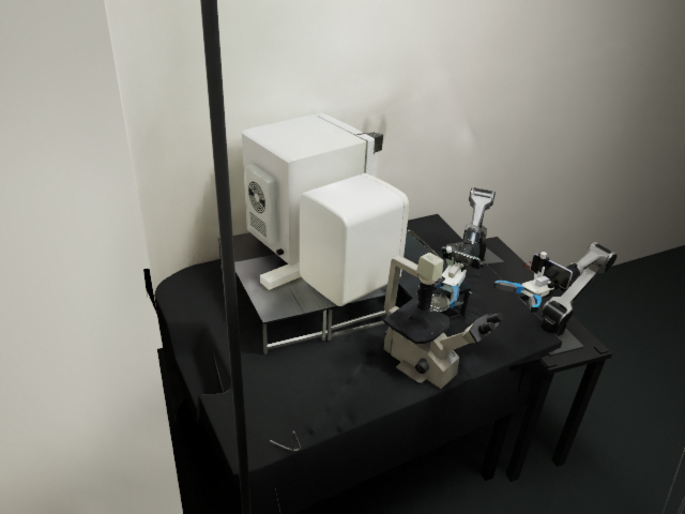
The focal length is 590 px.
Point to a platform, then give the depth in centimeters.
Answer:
(257, 256), 240.0 centimeters

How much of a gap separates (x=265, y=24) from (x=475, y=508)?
6.911ft

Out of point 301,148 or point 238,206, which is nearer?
point 301,148

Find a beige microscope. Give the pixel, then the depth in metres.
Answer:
[417,336], 1.996 metres

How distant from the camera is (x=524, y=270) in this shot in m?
2.68

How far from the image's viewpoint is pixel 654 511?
8.229 feet

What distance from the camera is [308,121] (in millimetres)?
2363

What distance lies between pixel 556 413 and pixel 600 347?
2.475 feet

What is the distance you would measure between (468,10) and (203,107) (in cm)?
119.4

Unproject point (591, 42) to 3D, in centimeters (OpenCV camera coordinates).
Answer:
(122.1, -105.3, 290.9)

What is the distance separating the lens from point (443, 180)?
296.8 cm

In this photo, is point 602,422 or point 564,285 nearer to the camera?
point 564,285

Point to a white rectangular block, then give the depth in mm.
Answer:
(277, 276), 2225 mm

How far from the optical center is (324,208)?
198.8 centimetres

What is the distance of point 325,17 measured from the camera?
7.430 feet

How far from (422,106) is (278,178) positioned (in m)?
0.89

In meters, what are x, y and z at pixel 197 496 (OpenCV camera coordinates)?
(-0.605, 0.998, 2.473)

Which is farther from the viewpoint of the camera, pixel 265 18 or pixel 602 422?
pixel 602 422

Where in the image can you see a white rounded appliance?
(354, 252)

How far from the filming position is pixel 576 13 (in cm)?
277.5

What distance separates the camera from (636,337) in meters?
3.44
